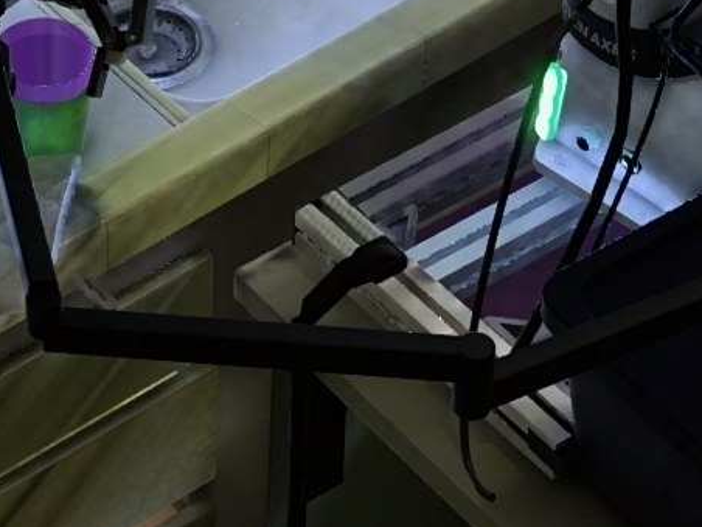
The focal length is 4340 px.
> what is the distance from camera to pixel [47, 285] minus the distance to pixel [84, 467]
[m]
-0.88 meters
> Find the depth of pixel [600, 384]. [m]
2.96 meters
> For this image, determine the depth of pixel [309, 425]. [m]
3.22 meters
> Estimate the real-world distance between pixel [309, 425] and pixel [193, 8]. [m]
0.60 meters
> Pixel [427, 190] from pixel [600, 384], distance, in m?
0.33 meters
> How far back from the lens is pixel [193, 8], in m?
3.71 meters
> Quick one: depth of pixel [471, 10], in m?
3.43 meters
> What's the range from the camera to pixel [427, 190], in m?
3.24 meters
